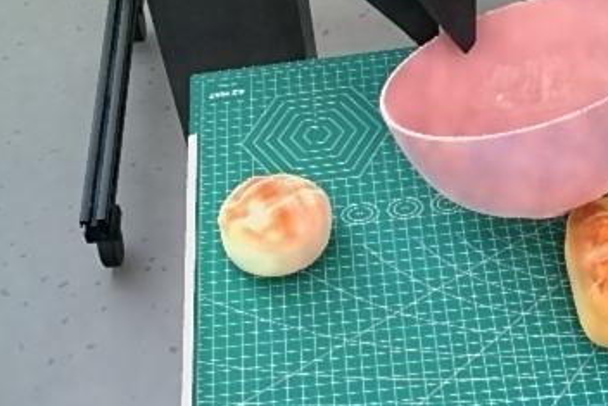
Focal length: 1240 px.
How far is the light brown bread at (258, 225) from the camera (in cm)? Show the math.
Actual span: about 7.8 cm
Edge pixels: (219, 225), (331, 225)
Span in the image = 331 - 219 = 112 px
Depth = focal length * actual span / span in the image = 1240 * 7.8 / 112 = 86.4 cm
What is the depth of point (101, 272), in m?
1.912
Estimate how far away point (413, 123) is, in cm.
88.1
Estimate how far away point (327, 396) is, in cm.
80.9
